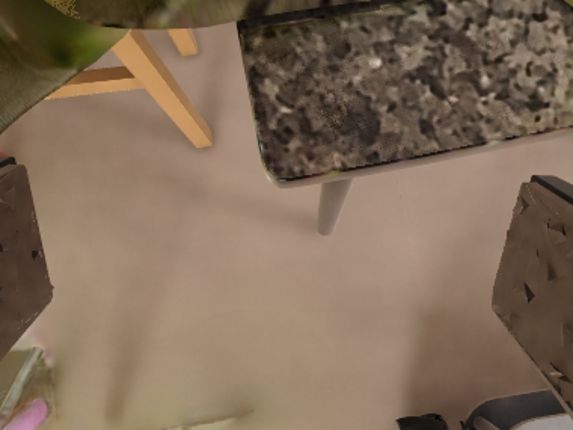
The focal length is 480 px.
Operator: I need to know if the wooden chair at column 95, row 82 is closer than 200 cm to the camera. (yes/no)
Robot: Yes.
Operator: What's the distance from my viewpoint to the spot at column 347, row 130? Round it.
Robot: 23 cm.
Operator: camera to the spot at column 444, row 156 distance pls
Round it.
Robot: 23 cm.
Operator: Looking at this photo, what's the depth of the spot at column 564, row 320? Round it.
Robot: 6 cm.
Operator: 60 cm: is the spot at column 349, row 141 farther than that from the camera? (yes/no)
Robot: No.
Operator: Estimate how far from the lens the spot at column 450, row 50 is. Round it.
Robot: 24 cm.
